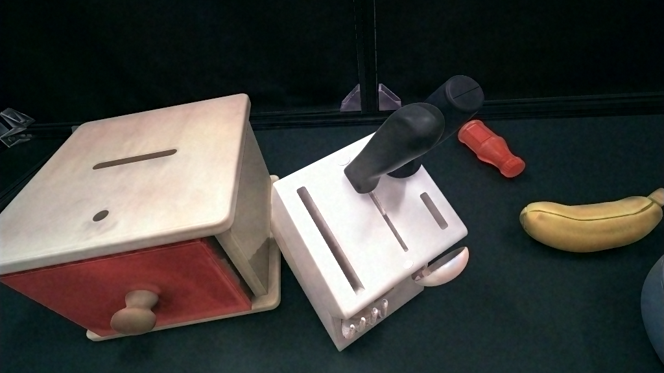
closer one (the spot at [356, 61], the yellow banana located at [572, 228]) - the yellow banana located at [572, 228]
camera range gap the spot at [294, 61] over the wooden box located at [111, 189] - 18.3 centimeters
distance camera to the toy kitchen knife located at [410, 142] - 9.1 centimeters
